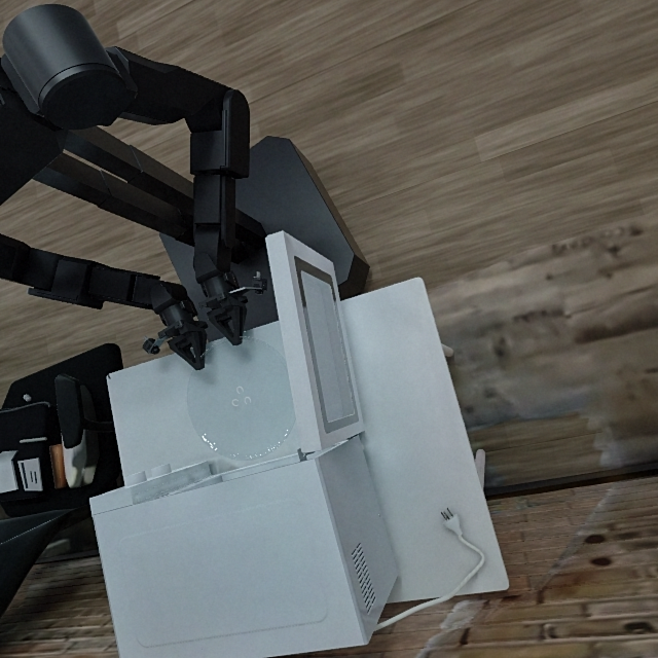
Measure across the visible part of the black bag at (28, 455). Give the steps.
Actual span ≈ 30.2 cm
Opposite edges: (28, 405), (28, 498)
Span in the image = 498 − 405 = 93 px
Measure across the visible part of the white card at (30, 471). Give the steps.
Actual span ≈ 10.0 cm
Opposite edges: (28, 459), (33, 490)
Span in the image = √((33 − 28)² + (490 − 459)²) = 31 px
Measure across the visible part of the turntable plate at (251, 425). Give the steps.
Actual span ≈ 24.8 cm
Opposite edges: (229, 342), (249, 460)
Span in the image = √((249 − 229)² + (460 − 342)²) = 120 px
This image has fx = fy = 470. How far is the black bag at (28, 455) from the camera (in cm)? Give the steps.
Distance from the camera = focal length × actual span ÷ span in the image = 470 × 30.2 ÷ 93 = 152.6 cm
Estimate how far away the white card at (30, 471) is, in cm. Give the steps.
Distance from the camera = focal length × actual span ÷ span in the image = 470 × 10.0 ÷ 31 = 151.6 cm
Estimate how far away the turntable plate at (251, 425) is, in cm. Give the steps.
Distance from the camera = focal length × actual span ÷ span in the image = 470 × 24.8 ÷ 120 = 97.1 cm
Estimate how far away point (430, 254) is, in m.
1.691
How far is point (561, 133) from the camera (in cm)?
157.9
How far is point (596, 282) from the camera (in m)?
1.516
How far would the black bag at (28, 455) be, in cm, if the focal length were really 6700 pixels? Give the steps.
Distance from the camera = focal length × actual span ÷ span in the image = 6700 × 30.2 ÷ 93 = 2175.7 cm
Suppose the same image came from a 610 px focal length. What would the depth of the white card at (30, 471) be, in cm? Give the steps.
Distance from the camera = focal length × actual span ÷ span in the image = 610 × 10.0 ÷ 31 = 196.8 cm
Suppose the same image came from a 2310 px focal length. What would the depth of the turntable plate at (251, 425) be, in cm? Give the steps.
Distance from the camera = focal length × actual span ÷ span in the image = 2310 × 24.8 ÷ 120 = 477.4 cm
